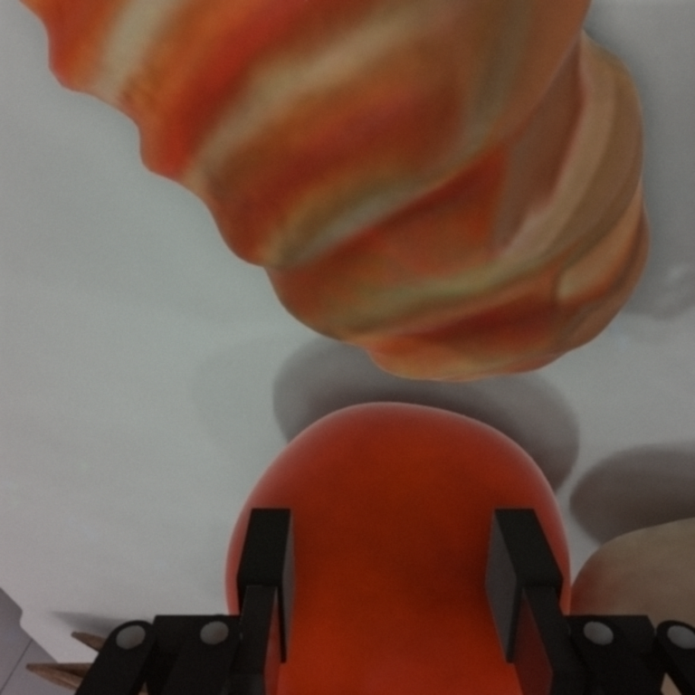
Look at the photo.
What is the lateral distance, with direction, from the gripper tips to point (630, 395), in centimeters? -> Right 5.2 centimeters.
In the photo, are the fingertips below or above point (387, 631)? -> Above.
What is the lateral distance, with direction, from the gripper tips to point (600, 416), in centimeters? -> Right 4.9 centimeters.
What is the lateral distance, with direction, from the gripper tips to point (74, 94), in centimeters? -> Left 5.9 centimeters.
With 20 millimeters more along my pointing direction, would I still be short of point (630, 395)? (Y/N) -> Y.
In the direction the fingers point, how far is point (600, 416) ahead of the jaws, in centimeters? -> 3.8 centimeters.
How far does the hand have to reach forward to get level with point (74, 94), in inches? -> 1.6 inches.
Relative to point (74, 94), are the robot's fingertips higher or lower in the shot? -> Lower.
